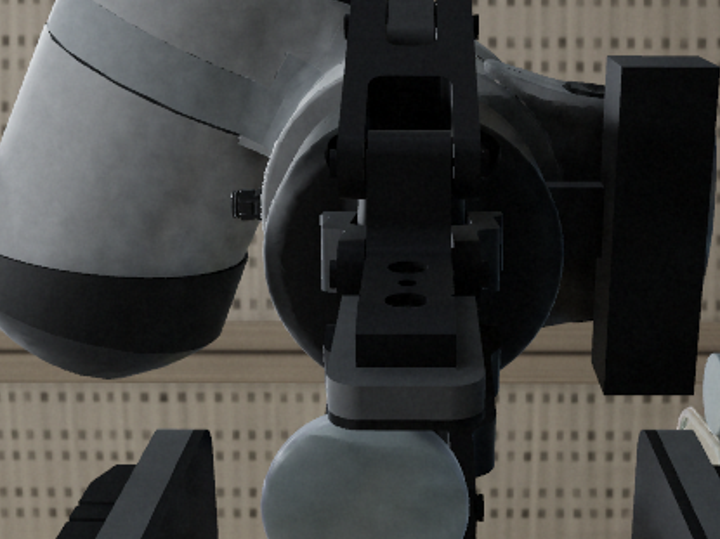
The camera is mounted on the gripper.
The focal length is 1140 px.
Estimate the distance from the camera to the point at (x=422, y=333). No need to be exact.
Answer:
Its depth is about 6in.
What's the depth to the point at (x=556, y=73)? No need to be exact.
Answer:
It's 44in away.
is the camera less than 20in away from the point at (x=269, y=387)
True or false?
Answer:
False.
How far is the point at (x=101, y=214) away from the point at (x=651, y=461)? No need to be exact.
Answer:
I get 11in.
Looking at this photo, what's the depth of the point at (x=101, y=214)? No need to be exact.
Answer:
Roughly 15in from the viewpoint.
What's the spatial distance between the point at (x=422, y=333) and the point at (x=556, y=73)? No need to be exact.
Answer:
39in
Let me know the depth of the point at (x=229, y=409). No need to be exact.
Answer:
Roughly 45in from the viewpoint.
How far is the point at (x=306, y=288) from me, looking through this camera? No need to be exact.
Answer:
Depth: 11in.
